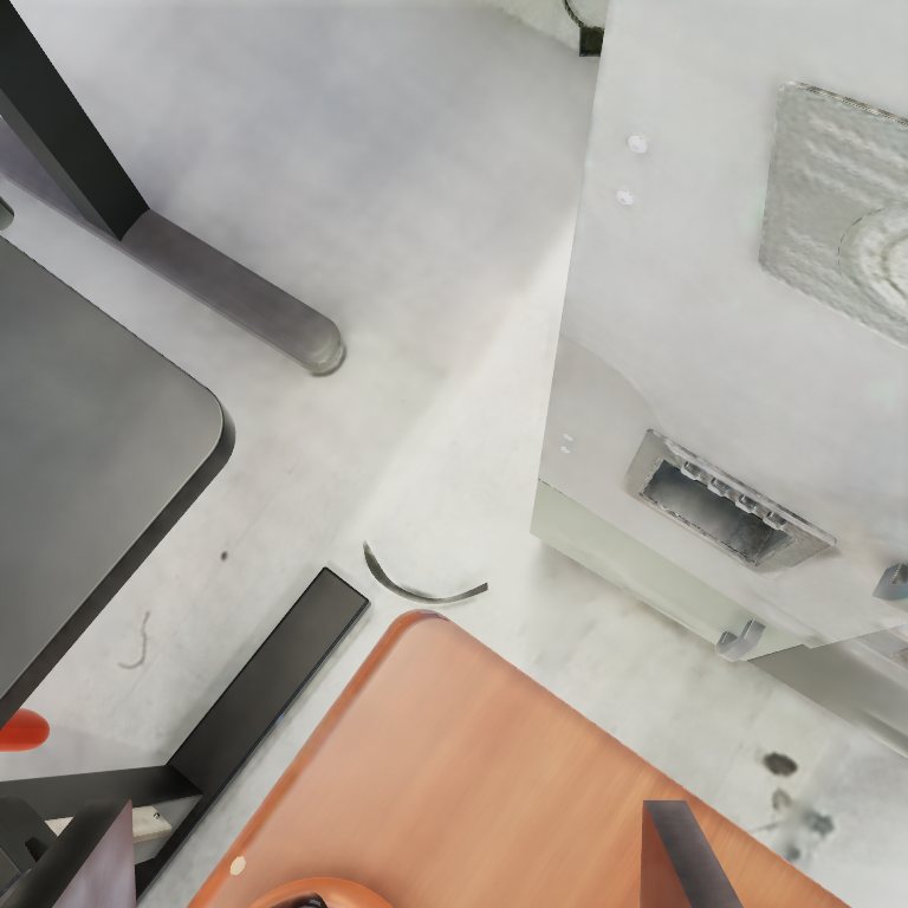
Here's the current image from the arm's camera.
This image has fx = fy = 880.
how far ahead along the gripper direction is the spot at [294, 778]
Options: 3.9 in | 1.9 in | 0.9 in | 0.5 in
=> 3.9 in
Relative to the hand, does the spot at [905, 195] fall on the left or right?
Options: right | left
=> right
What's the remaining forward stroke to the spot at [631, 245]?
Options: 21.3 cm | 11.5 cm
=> 21.3 cm
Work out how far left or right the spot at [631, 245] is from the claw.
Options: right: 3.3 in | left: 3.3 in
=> right: 3.3 in
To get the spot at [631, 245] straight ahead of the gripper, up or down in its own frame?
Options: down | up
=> up
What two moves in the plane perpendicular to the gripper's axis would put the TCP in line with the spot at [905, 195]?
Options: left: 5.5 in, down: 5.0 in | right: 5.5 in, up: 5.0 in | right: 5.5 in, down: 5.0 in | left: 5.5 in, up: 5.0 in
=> right: 5.5 in, up: 5.0 in
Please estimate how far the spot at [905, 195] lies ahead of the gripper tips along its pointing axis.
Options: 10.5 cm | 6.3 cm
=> 10.5 cm
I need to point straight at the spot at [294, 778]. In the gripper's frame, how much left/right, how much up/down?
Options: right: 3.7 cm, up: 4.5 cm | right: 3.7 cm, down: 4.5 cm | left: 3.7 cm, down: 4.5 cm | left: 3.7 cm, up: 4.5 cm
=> left: 3.7 cm, down: 4.5 cm
